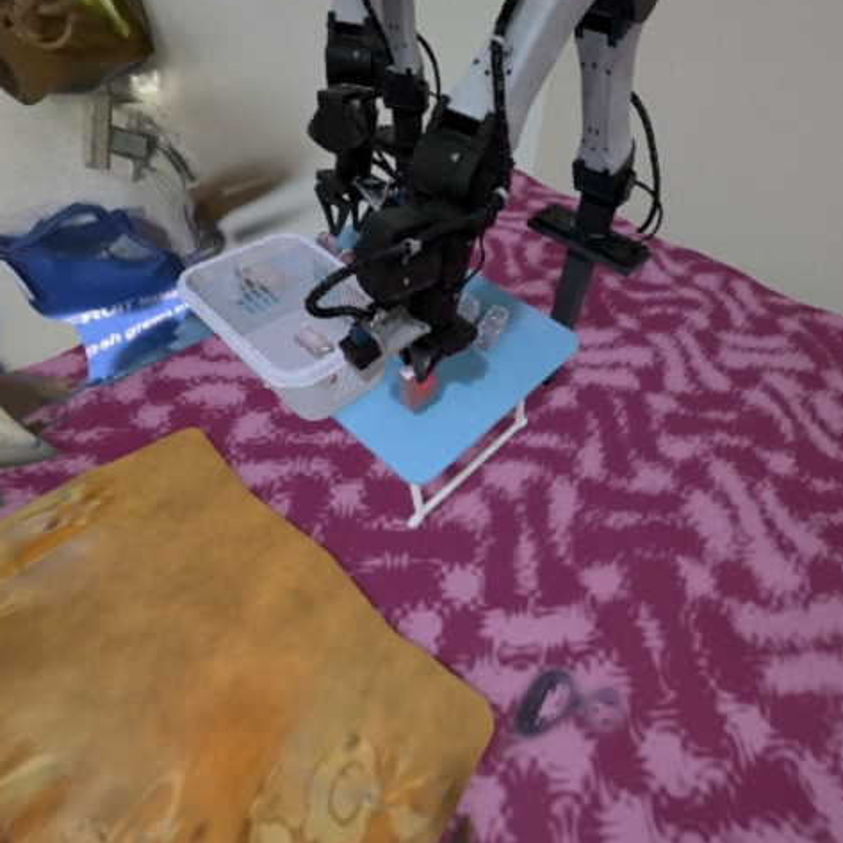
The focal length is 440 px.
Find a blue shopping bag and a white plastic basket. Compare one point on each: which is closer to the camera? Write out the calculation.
Blue shopping bag: at (134, 307), depth ≈ 92.1 cm
White plastic basket: at (282, 252), depth ≈ 70.2 cm
Comparison: 70.2 < 92.1
Closer to the camera: white plastic basket
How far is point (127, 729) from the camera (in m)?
0.579
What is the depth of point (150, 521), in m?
0.754
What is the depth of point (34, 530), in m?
0.719
